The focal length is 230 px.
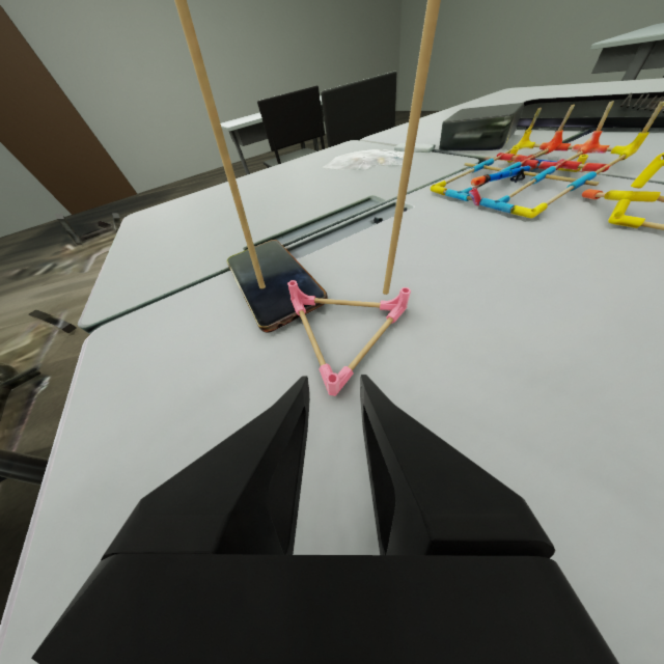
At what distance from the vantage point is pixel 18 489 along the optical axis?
2.629 ft

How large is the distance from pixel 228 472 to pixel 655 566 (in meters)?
0.181

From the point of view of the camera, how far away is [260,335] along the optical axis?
0.737 feet

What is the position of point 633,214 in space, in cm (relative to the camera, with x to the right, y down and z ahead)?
(33.5, -13.1, 25.4)

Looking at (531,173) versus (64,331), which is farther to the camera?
(64,331)

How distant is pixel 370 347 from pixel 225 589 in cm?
16.4

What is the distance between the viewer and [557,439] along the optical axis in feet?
0.432

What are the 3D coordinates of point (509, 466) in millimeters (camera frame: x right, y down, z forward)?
(99, 75, 127)

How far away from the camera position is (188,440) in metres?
0.167

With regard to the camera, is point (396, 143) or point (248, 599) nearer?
point (248, 599)

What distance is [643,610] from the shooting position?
0.091 meters

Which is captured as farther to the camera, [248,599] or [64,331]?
[64,331]

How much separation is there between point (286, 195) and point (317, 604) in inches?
22.06

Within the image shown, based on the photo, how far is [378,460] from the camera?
90mm

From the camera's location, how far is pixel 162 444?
0.168m

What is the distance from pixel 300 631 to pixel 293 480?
61 millimetres

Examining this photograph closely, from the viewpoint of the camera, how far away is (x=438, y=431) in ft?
0.474

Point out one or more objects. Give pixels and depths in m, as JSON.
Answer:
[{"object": "clear bag", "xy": [368, 159], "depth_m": 0.519}, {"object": "dark grey box", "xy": [502, 121], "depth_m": 0.424}, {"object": "wooden stick", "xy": [410, 142], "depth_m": 0.113}]
